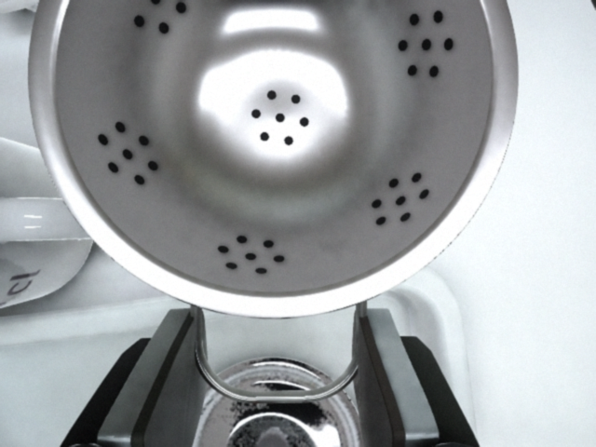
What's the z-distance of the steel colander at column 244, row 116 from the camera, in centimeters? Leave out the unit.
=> 12
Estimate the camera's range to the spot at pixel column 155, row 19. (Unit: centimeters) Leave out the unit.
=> 10
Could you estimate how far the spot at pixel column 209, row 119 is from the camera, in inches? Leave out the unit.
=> 4
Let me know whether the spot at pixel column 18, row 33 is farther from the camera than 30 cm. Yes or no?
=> No.
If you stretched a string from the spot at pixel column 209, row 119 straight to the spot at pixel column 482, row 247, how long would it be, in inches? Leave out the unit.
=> 7
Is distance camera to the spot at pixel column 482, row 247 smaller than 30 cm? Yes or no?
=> Yes.
